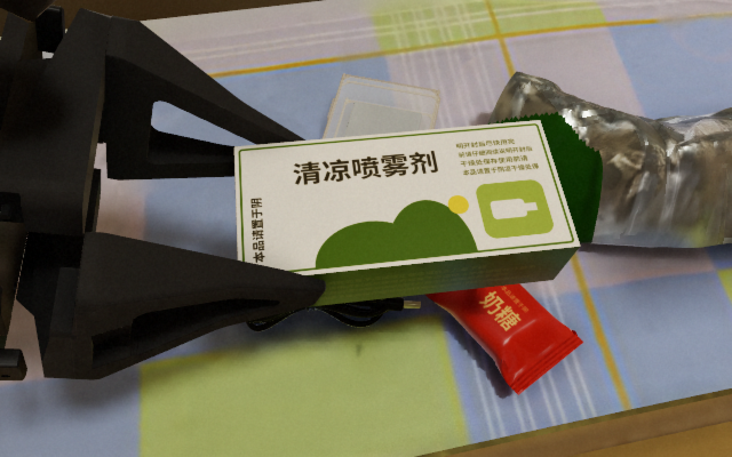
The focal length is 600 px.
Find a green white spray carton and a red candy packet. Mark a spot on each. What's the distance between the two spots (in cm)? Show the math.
Green white spray carton: pixel (329, 195), depth: about 20.8 cm
Red candy packet: pixel (523, 330), depth: about 27.2 cm
Offset in the image plane: about 10.2 cm
Depth offset = 27.2 - 20.8 = 6.4 cm
Total distance = sqrt(offset in the image plane^2 + depth offset^2) = sqrt(10.2^2 + 6.4^2) = 12.0 cm
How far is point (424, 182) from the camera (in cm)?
21.2
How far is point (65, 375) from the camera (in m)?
0.188
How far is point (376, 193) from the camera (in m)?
0.209
